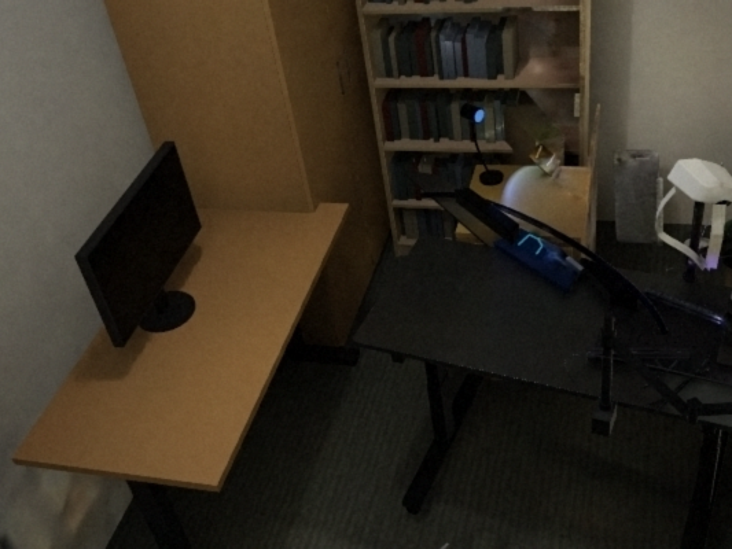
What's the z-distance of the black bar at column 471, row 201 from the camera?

about 318 centimetres

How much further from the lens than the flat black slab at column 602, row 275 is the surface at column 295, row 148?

about 44 centimetres

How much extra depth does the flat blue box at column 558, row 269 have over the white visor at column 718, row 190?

about 38 centimetres

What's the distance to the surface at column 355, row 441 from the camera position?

about 349 centimetres

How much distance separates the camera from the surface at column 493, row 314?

about 281 centimetres

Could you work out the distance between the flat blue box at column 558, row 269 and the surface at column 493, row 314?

about 27 centimetres

